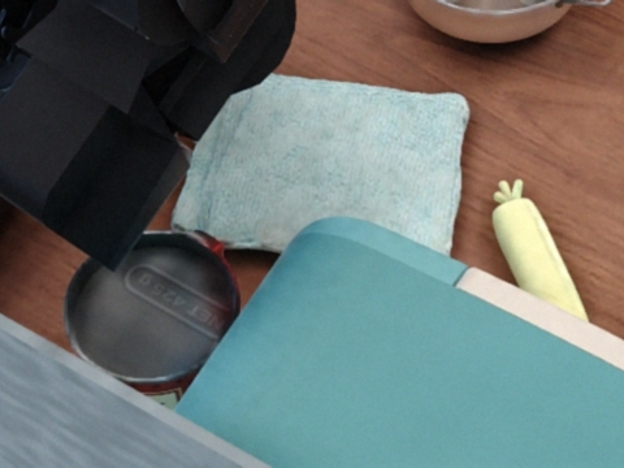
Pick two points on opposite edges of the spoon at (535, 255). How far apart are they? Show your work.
Real size ≈ 2.1 cm
Edges: (510, 267), (556, 246)
Apparent size = √((556 - 510)² + (267 - 246)²) = 51 px
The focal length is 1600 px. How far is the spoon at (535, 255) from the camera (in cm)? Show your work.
Depth = focal length · real size / apparent size = 1600 · 2.1 / 51 = 65.9 cm
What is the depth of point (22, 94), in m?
0.524
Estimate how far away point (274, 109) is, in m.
0.730
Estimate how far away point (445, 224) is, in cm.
69.2
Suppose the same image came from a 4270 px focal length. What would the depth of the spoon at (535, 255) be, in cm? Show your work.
Depth = focal length · real size / apparent size = 4270 · 2.1 / 51 = 175.8 cm
